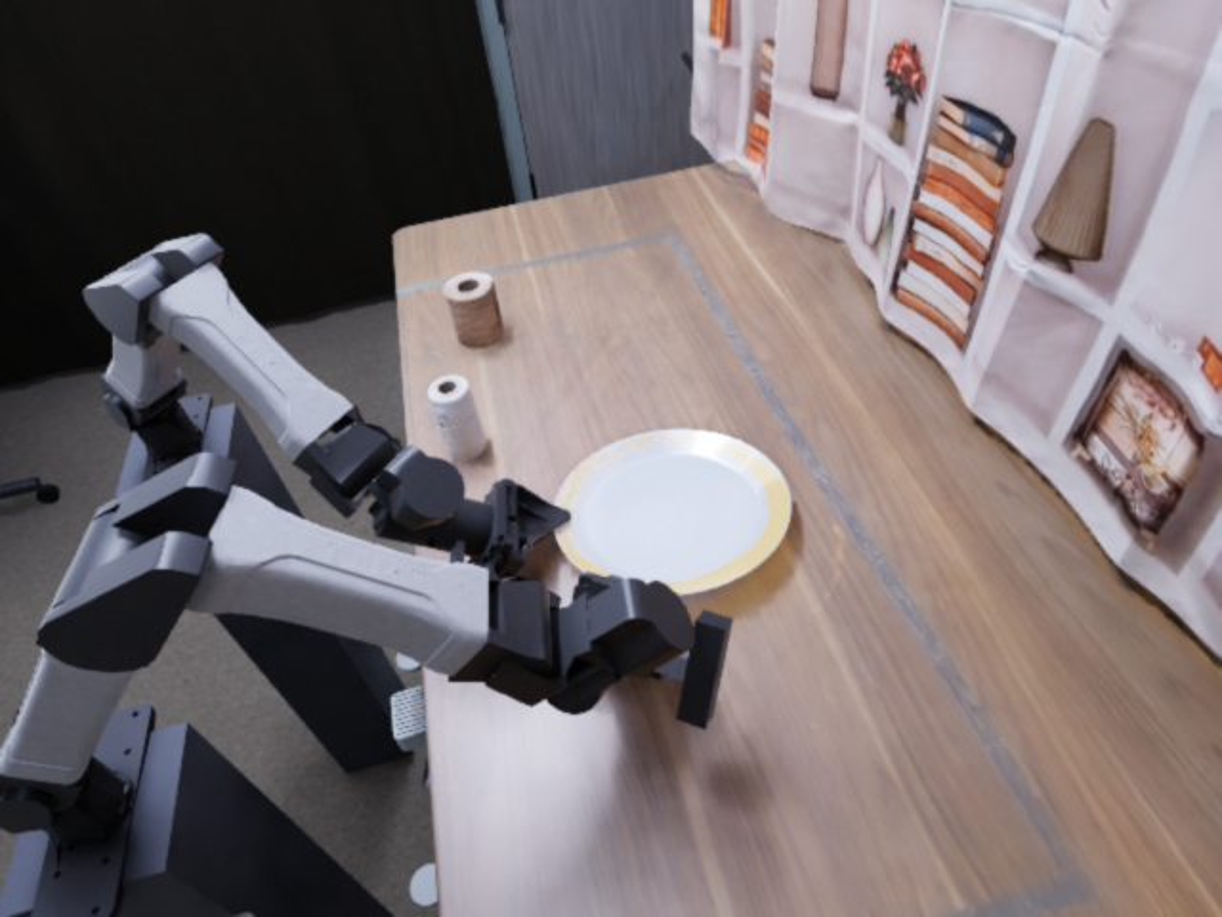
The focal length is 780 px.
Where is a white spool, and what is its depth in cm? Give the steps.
Pixel: (447, 411)
Edges: (444, 376), (471, 458)
Apparent size = √((471 − 444)² + (458 − 376)²) = 86 px
Physical size ≈ 10.6 cm
Depth = focal length × physical size / apparent size = 780 × 10.6 / 86 = 96.1 cm
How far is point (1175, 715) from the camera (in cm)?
67.0
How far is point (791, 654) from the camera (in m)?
0.748
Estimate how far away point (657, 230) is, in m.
1.323
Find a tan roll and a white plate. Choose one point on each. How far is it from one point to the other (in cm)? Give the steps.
Tan roll: pixel (478, 316), depth ≈ 110.2 cm
White plate: pixel (711, 512), depth ≈ 86.4 cm
Difference in the image plane ≈ 39.5 cm
Depth difference = 110.2 − 86.4 = 23.8 cm
Straight-line distance = √(difference in the image plane² + depth difference²) = √(39.5² + 23.8²) = 46.1 cm
